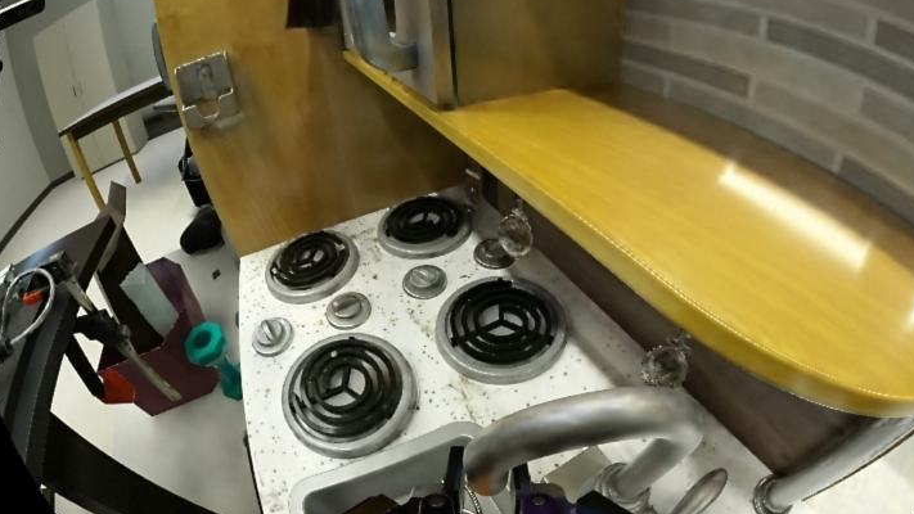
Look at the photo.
My fingers vs the round utensil @ (667, 369): how far apart, left to right in centimeters?
Right 13.2 cm.

How much higher or lower than the tool line is the round utensil @ (667, 369), as seen by the wrist camera in centimeters?
Up 0.7 cm.

Would the round utensil @ (667, 369) remain out ahead of the end effector after it moves 4 cm forward?
Yes.

